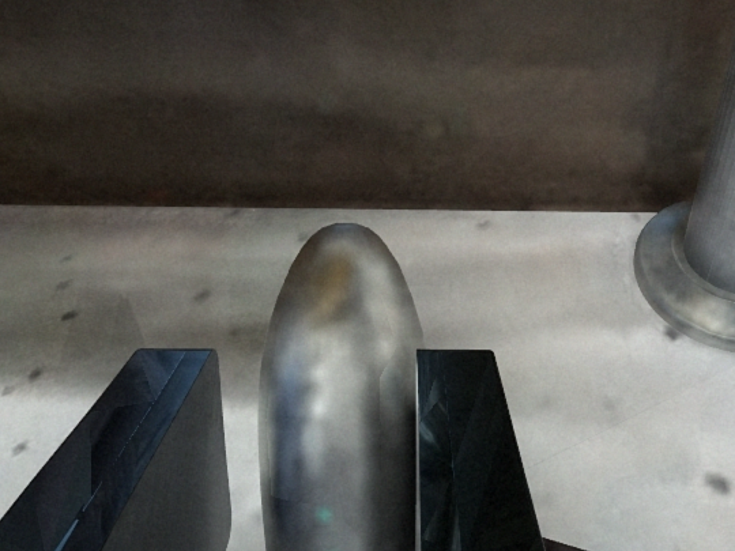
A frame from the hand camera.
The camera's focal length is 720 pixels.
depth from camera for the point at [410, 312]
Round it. 7cm
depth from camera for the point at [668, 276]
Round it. 16cm
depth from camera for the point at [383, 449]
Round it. 7cm
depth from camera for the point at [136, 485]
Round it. 5cm
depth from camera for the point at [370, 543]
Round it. 7cm
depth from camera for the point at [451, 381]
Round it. 6cm
